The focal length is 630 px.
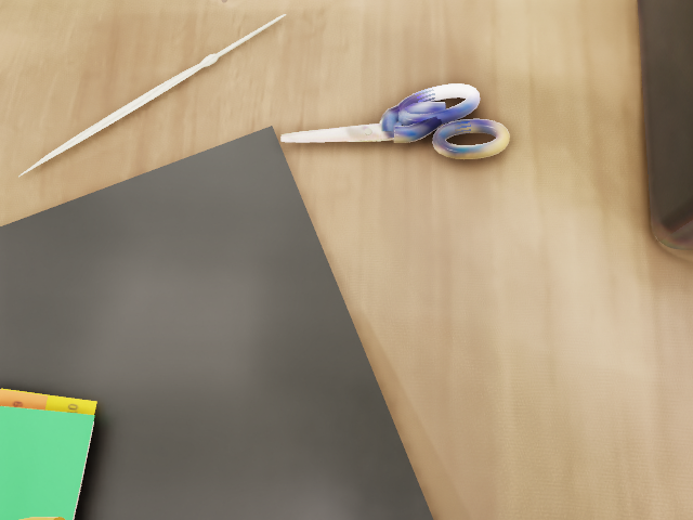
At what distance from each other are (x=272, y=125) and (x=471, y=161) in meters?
0.12

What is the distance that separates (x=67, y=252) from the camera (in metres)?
0.37

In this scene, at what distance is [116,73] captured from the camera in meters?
0.40

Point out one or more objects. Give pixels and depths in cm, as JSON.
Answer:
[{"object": "scissors", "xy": [417, 108], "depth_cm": 37.9}, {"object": "long thin white strip", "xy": [177, 79], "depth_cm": 39.6}]

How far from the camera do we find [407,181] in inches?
14.77

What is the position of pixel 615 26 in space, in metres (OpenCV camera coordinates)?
(0.171, -0.148, 0.401)

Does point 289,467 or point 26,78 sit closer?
point 289,467

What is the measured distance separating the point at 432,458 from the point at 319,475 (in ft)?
0.20

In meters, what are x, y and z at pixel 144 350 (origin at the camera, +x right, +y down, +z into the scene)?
(-0.112, 0.050, 0.349)

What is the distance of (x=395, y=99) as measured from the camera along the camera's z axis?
0.39m

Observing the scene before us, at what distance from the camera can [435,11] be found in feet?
1.34

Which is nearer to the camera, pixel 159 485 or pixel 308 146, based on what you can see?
pixel 159 485

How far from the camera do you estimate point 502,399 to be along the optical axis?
338 millimetres

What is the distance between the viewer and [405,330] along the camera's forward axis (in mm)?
350

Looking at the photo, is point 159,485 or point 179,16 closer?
point 159,485

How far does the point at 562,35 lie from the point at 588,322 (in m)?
0.18

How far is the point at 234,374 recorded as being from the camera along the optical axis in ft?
1.13

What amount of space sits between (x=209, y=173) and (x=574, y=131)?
22.1cm
